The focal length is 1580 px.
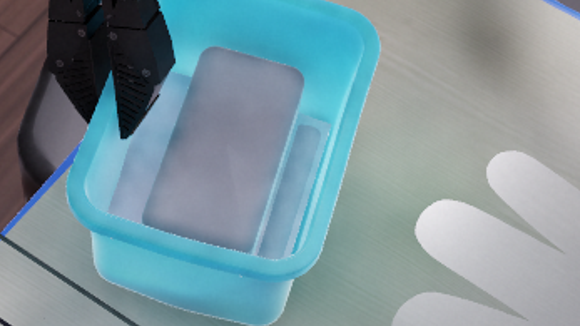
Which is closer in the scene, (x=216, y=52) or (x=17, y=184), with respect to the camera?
(x=216, y=52)

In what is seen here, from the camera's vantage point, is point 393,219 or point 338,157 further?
point 393,219

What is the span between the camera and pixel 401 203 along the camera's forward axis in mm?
1050

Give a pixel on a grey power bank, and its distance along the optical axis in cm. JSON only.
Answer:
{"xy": [251, 129], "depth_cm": 96.6}

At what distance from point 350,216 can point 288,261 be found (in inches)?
6.86

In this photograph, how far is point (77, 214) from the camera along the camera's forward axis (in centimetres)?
87.7

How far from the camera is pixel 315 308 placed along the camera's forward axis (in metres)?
1.003

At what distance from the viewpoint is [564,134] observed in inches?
42.84

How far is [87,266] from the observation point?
1.009m

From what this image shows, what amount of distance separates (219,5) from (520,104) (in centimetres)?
24.0

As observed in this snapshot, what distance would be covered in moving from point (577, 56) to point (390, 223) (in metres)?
0.198

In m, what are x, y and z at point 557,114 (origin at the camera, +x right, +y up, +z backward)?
(0.185, 0.033, -1.097)

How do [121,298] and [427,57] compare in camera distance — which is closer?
[121,298]

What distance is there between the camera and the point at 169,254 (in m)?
0.874

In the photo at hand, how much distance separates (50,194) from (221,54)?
15.1 centimetres

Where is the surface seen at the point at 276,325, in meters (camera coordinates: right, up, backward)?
(-0.008, -0.102, -0.995)

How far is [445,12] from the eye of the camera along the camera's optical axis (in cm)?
113.9

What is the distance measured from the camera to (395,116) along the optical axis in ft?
3.568
